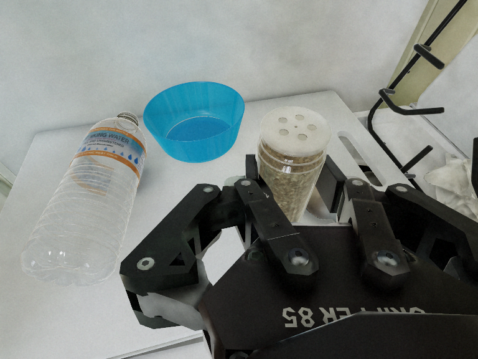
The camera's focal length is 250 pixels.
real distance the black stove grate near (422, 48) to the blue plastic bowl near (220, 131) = 250 millimetres.
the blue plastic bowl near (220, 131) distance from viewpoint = 340 millimetres.
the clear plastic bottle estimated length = 163 millimetres.
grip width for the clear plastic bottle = 65 millimetres.
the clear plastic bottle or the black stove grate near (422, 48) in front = The clear plastic bottle.
